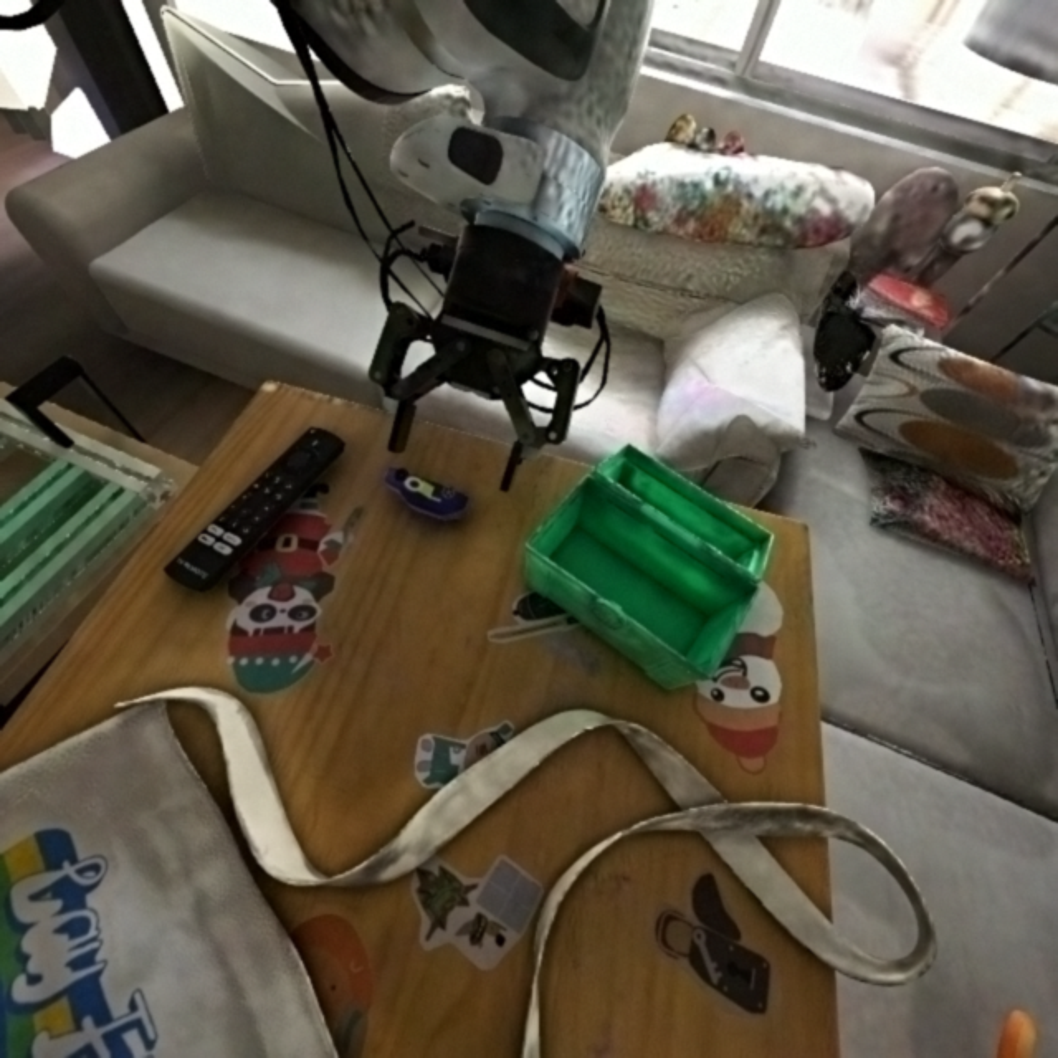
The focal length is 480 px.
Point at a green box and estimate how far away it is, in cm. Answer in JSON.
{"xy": [622, 521], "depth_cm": 35.5}
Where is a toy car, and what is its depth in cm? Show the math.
Pixel: (442, 496)
Endpoints: (383, 479), (469, 511)
Span in pixels = √((469 − 383)² + (511 − 479)²) = 92 px
Actual span ≈ 6.8 cm
Depth = focal length × actual span / span in pixels = 480 × 6.8 / 92 = 35.5 cm
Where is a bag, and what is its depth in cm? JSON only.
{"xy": [123, 913], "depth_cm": 24.4}
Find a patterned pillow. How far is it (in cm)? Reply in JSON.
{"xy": [817, 205], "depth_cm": 115.7}
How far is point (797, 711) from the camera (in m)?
0.341
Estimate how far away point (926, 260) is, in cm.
143.4
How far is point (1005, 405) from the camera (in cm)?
107.8
